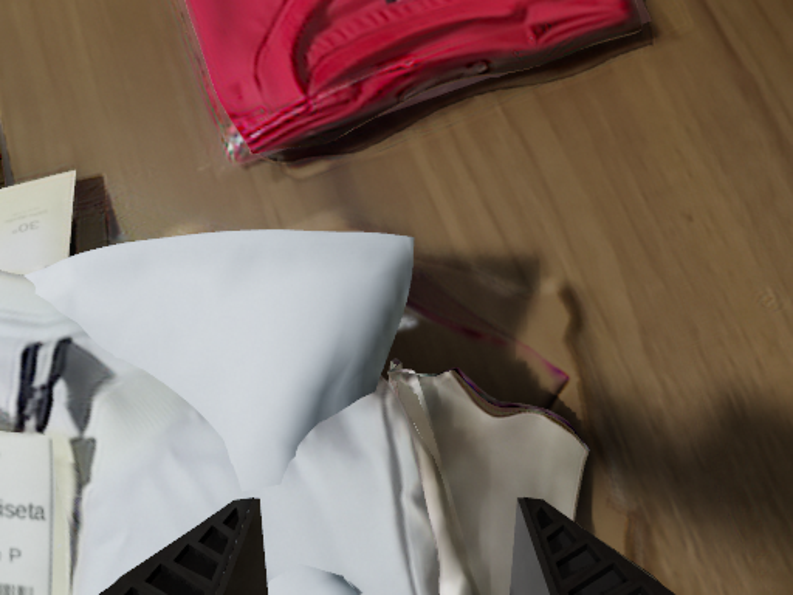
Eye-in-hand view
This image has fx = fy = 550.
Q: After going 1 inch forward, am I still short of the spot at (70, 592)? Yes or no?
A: Yes.
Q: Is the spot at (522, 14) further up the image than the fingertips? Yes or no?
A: Yes.
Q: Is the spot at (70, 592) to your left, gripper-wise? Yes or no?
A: Yes.
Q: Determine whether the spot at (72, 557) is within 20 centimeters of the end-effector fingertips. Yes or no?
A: Yes.
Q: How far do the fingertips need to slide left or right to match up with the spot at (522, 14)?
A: Right 5.6 centimeters.
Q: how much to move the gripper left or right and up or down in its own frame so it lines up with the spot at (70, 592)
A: Left 10.2 centimeters, down 6.7 centimeters.
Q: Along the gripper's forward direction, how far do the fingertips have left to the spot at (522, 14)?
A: 18.1 centimeters.
